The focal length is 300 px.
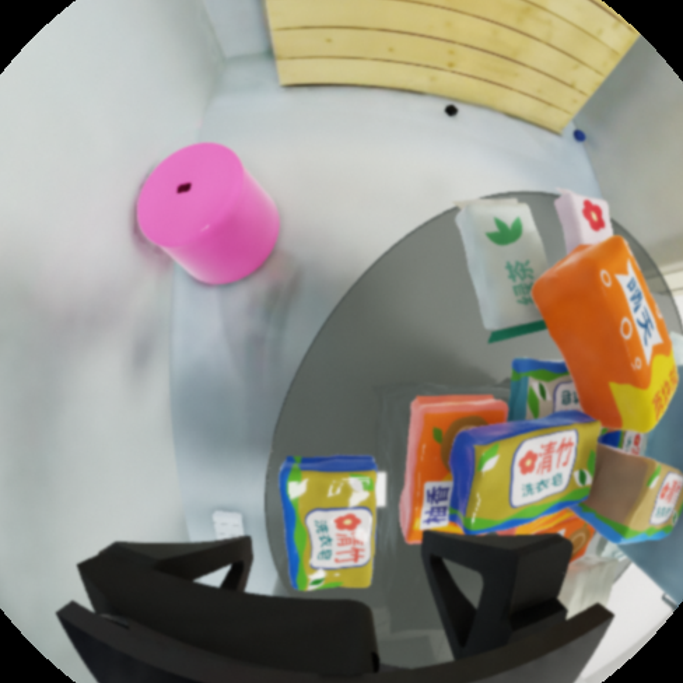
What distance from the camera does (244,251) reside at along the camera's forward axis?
54.1 cm

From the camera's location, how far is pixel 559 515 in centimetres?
17.6

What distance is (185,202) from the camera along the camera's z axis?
16.29 inches

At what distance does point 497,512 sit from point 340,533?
0.104 m

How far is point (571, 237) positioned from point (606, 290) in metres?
0.125

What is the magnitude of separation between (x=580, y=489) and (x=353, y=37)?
3.038ft

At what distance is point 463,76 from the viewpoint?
550mm

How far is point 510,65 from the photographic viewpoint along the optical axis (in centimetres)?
46.5

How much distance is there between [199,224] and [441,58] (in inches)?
29.81

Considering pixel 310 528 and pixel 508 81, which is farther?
pixel 508 81

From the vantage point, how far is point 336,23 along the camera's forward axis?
0.415 metres

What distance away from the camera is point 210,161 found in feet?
1.365

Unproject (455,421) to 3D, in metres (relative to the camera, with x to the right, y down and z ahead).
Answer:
(0.073, 0.052, 0.177)

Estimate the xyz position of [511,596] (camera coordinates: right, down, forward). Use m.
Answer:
(0.043, 0.064, 0.046)

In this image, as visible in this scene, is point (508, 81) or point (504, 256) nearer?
point (504, 256)

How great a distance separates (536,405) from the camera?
0.179m

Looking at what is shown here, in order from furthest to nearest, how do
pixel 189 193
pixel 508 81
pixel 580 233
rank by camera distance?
1. pixel 508 81
2. pixel 189 193
3. pixel 580 233
